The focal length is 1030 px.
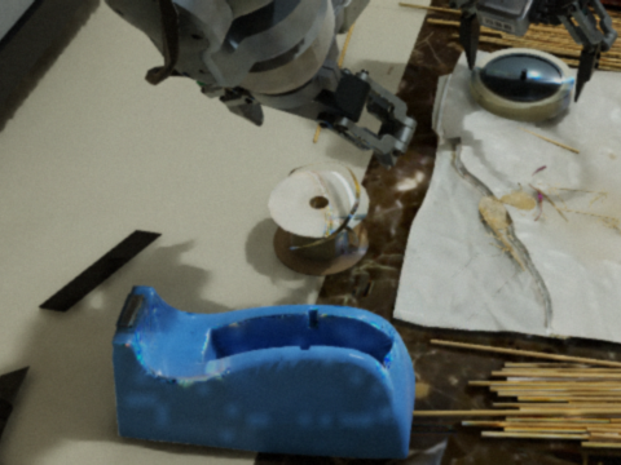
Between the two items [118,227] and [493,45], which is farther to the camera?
[493,45]

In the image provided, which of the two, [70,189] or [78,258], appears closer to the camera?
[78,258]

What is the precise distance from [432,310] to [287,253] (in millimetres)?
127

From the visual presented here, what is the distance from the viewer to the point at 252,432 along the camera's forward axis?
0.672 metres

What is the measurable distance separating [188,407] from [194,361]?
3.1 centimetres

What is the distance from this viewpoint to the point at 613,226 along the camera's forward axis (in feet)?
2.693

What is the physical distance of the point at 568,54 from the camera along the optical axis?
39.19 inches

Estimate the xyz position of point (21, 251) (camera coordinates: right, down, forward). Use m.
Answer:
(-0.231, 0.015, 0.833)

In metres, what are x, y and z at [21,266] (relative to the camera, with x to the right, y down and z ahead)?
(-0.228, 0.027, 0.820)

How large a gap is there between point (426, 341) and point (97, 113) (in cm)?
39.7

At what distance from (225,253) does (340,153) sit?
15.3cm

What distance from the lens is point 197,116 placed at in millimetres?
950

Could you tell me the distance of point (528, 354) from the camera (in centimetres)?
73.2

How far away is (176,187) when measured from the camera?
0.881 m

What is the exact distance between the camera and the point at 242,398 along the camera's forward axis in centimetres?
65.5

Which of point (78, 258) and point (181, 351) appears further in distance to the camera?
point (78, 258)

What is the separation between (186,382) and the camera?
657mm

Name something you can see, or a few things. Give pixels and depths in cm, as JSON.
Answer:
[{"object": "pale yellow plant scrap", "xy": [511, 199], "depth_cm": 84.1}, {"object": "blue tape dispenser", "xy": [365, 384], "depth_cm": 63.5}]
